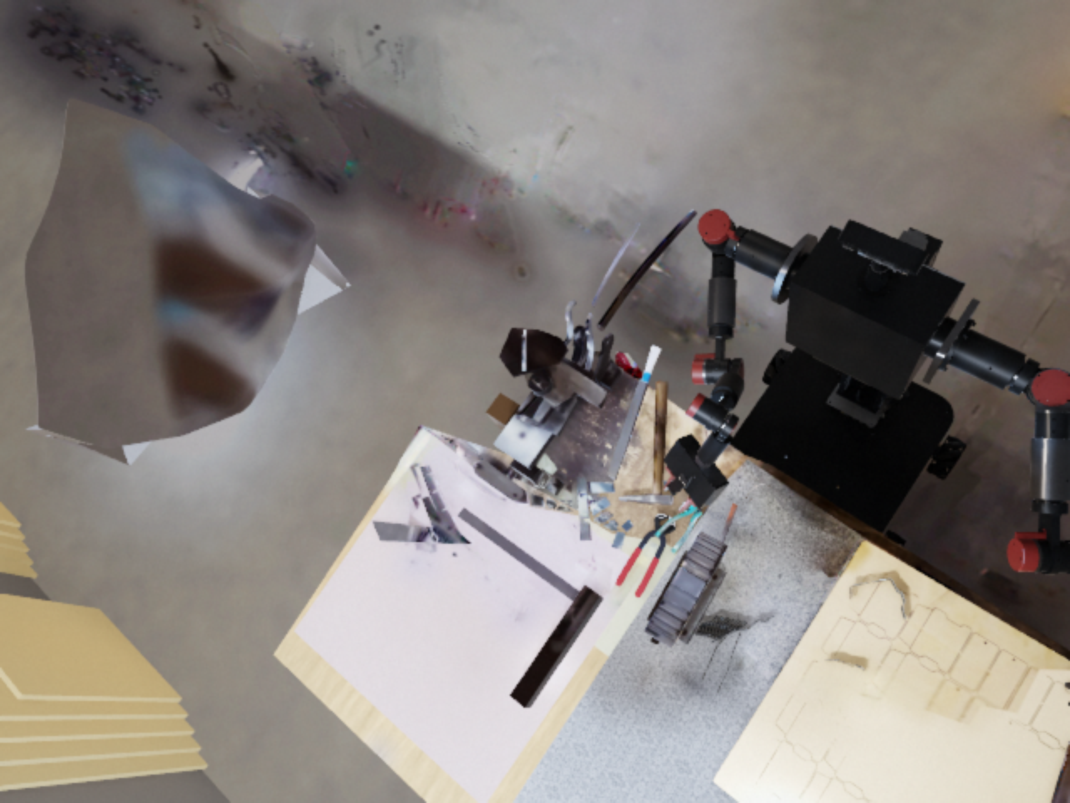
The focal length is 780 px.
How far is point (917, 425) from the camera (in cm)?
252.8
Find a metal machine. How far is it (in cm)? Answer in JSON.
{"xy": [579, 417], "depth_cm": 206.3}
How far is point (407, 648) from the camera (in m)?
1.96
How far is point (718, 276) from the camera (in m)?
1.85
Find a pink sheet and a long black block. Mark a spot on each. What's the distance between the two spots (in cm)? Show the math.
Pink sheet: pixel (458, 656), depth ≈ 191.7 cm
Long black block: pixel (557, 651), depth ≈ 178.0 cm
Offset in the image plane ≈ 24.7 cm
Depth offset = 191.7 − 178.0 = 13.7 cm
Total distance = √(offset in the image plane² + depth offset²) = √(24.7² + 13.7²) = 28.2 cm
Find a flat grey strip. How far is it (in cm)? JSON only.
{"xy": [562, 589], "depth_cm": 191.0}
